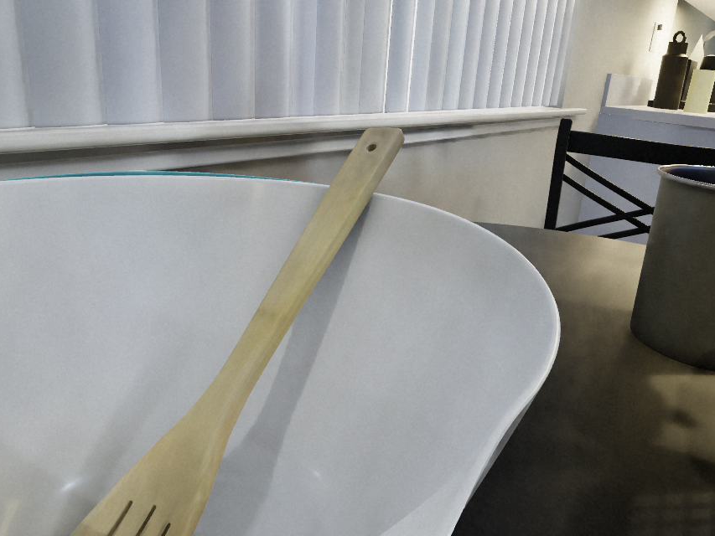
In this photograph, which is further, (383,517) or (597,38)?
(597,38)

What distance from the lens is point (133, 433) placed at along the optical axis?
0.328 meters

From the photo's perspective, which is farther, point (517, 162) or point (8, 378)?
point (517, 162)

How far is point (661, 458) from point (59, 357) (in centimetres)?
37.2

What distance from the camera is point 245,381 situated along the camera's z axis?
26.2 centimetres

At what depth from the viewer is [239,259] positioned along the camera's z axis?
352mm

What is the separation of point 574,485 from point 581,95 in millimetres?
1819

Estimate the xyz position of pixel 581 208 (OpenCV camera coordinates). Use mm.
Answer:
(879, -235, 2200)

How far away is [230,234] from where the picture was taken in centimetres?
35.2

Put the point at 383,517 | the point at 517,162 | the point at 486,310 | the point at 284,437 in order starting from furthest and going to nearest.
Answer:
the point at 517,162, the point at 284,437, the point at 383,517, the point at 486,310

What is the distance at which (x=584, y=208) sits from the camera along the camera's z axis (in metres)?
2.193

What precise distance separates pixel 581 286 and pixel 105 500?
0.567m

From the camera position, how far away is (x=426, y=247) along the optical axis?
0.954 ft

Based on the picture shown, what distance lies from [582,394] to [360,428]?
0.217 meters

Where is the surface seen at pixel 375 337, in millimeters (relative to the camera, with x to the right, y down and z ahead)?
(10, 38, 312)

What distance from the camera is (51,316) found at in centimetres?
31.4

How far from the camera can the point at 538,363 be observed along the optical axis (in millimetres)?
160

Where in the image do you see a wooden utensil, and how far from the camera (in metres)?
(173,504), 0.237 metres
